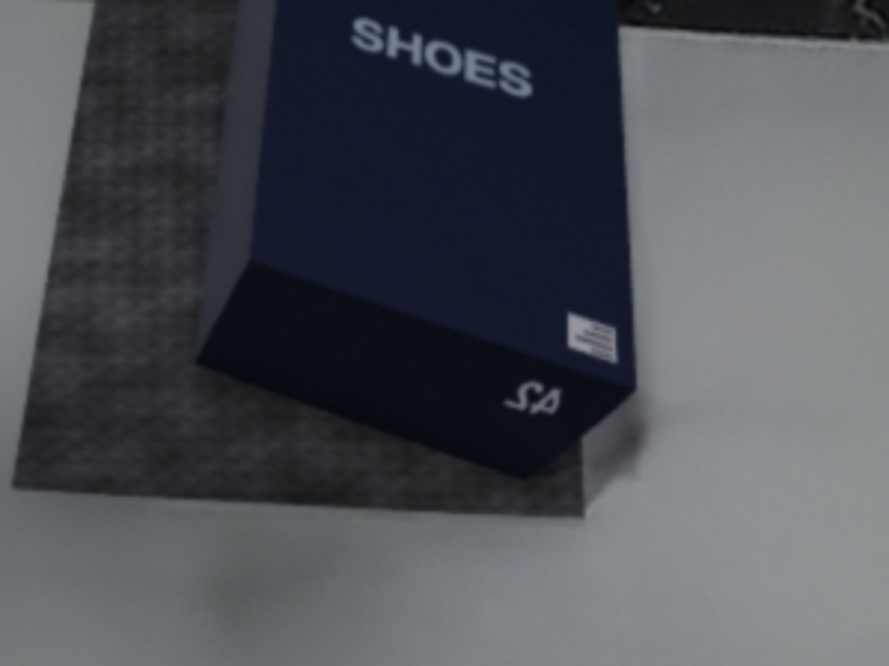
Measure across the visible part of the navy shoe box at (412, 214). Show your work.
Actual size ≈ 22.0 cm
Opposite edges: (211, 214), (627, 214)
Apparent size = 627 - 211 = 416 px
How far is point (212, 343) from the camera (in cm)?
75.7
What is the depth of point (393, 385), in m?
0.718
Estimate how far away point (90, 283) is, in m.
0.811
